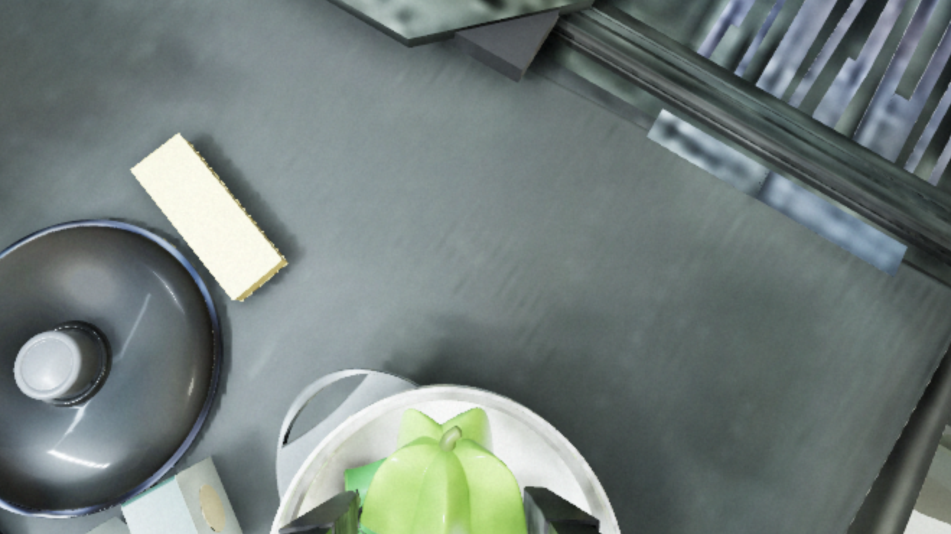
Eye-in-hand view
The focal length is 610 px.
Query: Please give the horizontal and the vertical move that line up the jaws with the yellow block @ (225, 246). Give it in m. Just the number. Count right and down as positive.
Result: -0.094, -0.071
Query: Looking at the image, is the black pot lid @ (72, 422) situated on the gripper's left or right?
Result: left
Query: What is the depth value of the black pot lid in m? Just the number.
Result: 0.247
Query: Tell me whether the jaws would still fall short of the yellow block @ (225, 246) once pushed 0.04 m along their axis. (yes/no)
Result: yes
